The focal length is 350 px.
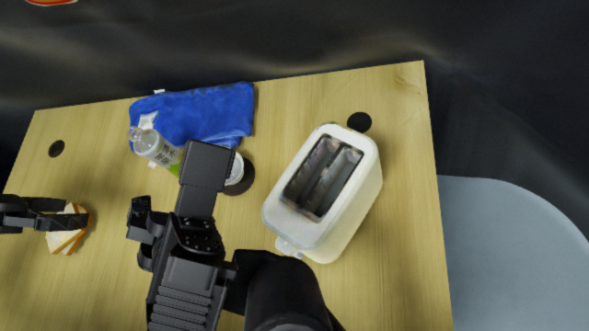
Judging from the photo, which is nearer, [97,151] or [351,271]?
[351,271]

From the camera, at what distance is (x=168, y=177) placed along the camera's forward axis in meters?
0.884

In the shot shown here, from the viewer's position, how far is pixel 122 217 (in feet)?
2.870

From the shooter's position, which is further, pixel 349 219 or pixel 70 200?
pixel 70 200

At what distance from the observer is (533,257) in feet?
4.053

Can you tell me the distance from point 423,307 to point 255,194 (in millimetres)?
413

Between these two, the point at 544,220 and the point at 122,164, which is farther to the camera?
the point at 544,220

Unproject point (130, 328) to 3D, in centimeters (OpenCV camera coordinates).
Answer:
(-35.8, 35.6, 75.4)

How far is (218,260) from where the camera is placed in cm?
28.1

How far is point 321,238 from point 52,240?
0.707 meters

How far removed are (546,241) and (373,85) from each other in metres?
0.952

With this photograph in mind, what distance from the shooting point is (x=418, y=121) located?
75.9 cm

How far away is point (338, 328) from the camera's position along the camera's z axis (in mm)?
291

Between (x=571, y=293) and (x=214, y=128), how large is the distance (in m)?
1.285

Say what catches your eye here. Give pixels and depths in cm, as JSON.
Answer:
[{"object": "cream toaster", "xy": [331, 211], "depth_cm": 56.3}, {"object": "water bottle", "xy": [164, 157], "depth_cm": 74.7}, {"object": "bread slice", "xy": [75, 243], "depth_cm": 85.1}]

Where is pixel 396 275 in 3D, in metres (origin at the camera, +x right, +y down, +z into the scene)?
(0.192, 0.207, 0.652)

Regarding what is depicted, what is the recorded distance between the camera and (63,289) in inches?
33.08

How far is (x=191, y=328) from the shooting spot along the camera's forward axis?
0.272 m
